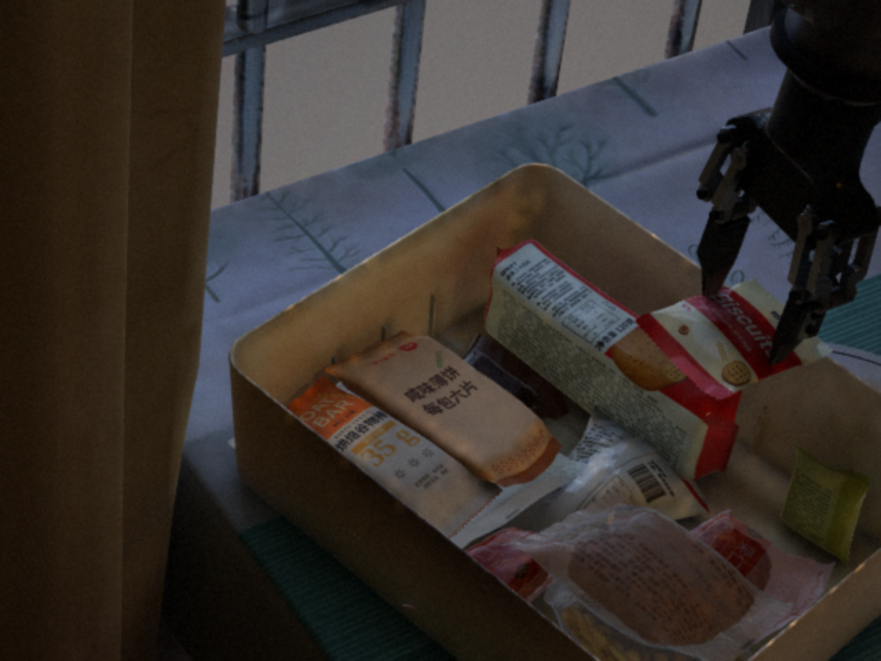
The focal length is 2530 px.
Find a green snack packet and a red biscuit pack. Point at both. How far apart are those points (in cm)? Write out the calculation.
Green snack packet: pixel (822, 521), depth: about 135.4 cm
Red biscuit pack: pixel (585, 329), depth: about 139.1 cm
Difference across the image: about 16.1 cm
Depth difference = 139.1 - 135.4 = 3.7 cm
Total distance = sqrt(difference across the image^2 + depth difference^2) = sqrt(16.1^2 + 3.7^2) = 16.5 cm
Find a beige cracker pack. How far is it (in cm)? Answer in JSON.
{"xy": [415, 369], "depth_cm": 137.8}
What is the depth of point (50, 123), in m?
1.106
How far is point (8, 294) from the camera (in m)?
1.182
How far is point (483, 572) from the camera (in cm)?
122.8
